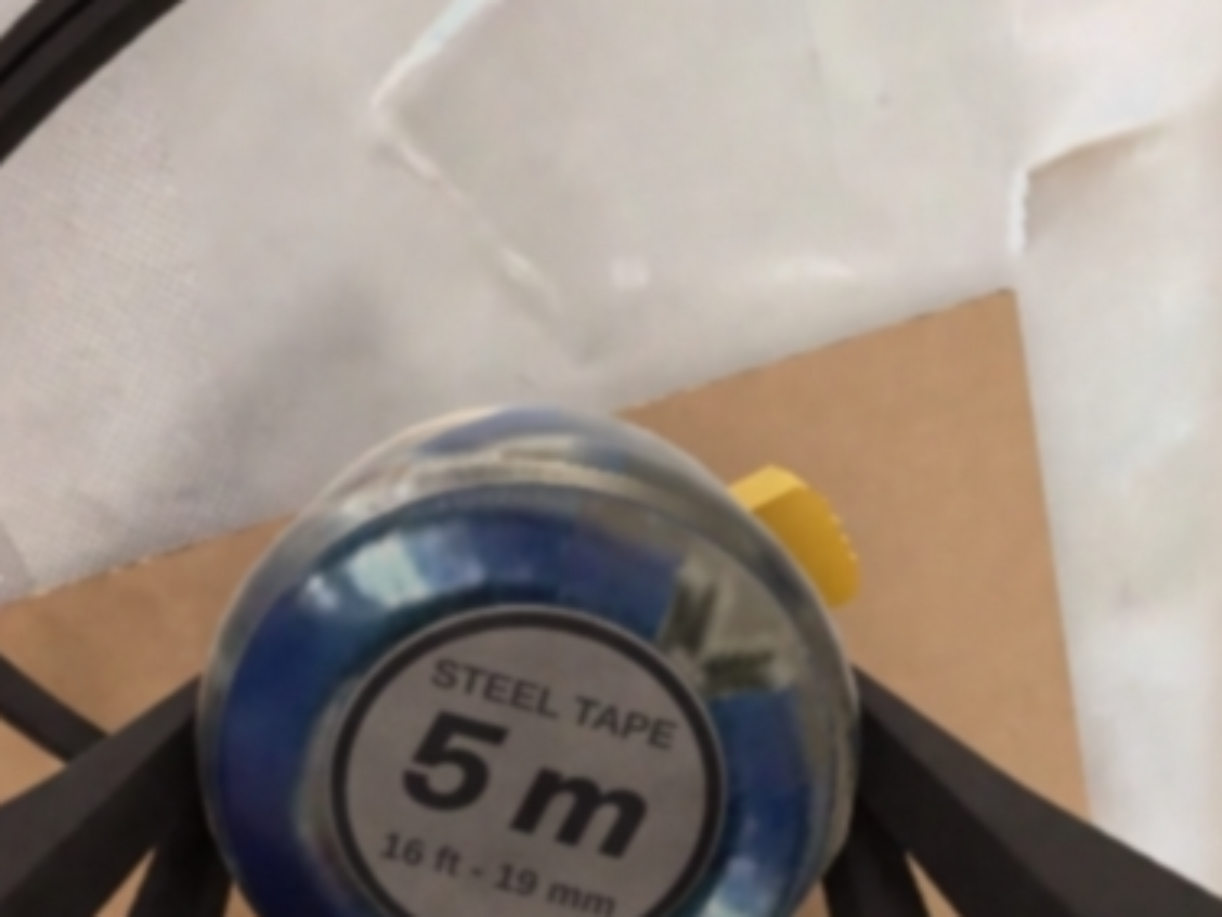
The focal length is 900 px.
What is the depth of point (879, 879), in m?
0.095
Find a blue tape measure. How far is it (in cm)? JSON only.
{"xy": [469, 684], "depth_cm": 8.6}
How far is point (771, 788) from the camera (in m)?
0.088
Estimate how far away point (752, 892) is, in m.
0.090
